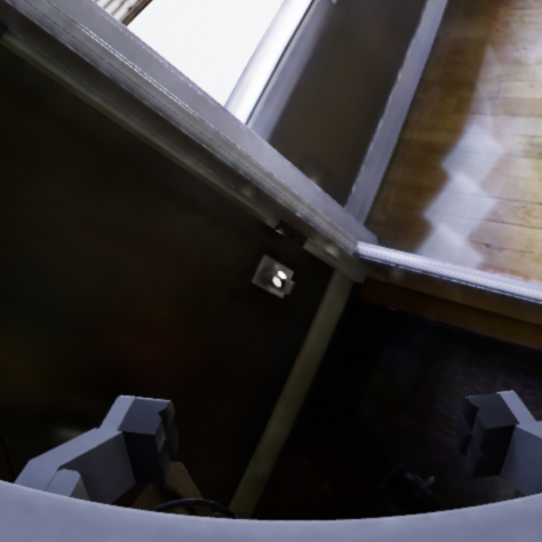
Which object, the point at (65, 236) or the point at (302, 262), has more distance to the camera?
Answer:
The point at (302, 262).
What depth does the camera see the point at (297, 215) at? A rough figure will do.
Answer:
Roughly 86cm.
Farther one, the point at (6, 226) or the point at (358, 269)?
Answer:
The point at (358, 269).
Which one is farther, camera-wise: the point at (310, 487) or the point at (262, 182)?
Answer:
The point at (310, 487).
